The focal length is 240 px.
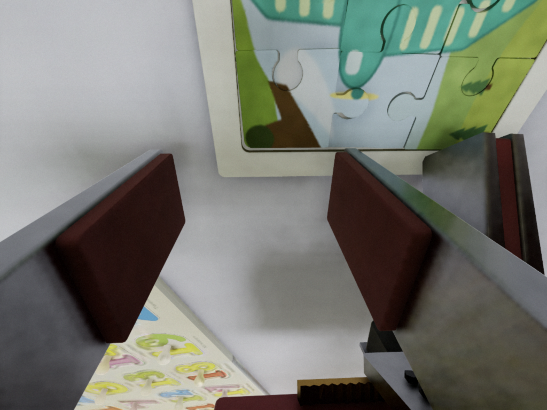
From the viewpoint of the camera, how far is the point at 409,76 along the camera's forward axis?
71 millimetres

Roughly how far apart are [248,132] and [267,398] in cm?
9.1

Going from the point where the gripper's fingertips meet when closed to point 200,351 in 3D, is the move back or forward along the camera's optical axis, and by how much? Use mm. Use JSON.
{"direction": "forward", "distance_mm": 108}

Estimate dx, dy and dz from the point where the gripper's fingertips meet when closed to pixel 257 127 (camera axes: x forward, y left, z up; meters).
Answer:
(0.003, 0.000, 0.020)

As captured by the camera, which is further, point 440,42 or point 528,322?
point 440,42

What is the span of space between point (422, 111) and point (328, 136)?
0.03 metres

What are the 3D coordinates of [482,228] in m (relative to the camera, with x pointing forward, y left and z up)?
(0.065, -0.056, -0.006)

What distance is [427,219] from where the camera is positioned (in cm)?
3.7

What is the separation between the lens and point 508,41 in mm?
67

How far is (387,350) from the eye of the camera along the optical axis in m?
0.10

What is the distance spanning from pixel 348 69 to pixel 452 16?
0.091ft

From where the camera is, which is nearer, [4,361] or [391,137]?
[4,361]

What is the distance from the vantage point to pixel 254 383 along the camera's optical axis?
24.1 cm

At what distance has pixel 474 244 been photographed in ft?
0.10

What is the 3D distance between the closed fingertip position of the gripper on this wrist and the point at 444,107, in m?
0.07

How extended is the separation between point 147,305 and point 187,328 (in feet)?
0.11

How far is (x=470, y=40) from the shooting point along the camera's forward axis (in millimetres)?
66

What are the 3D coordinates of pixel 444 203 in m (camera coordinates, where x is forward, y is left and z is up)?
(0.078, -0.055, 0.001)

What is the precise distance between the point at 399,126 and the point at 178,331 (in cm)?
17.3

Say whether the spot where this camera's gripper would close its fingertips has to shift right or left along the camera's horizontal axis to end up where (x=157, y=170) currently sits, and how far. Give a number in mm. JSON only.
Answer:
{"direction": "left", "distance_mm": 23}

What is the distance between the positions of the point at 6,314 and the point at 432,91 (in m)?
0.10

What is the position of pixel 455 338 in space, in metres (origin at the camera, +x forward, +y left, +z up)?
(0.032, -0.024, -0.017)

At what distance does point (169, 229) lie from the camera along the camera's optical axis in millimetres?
66

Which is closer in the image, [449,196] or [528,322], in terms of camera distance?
[528,322]

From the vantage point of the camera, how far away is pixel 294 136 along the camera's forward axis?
0.08 metres
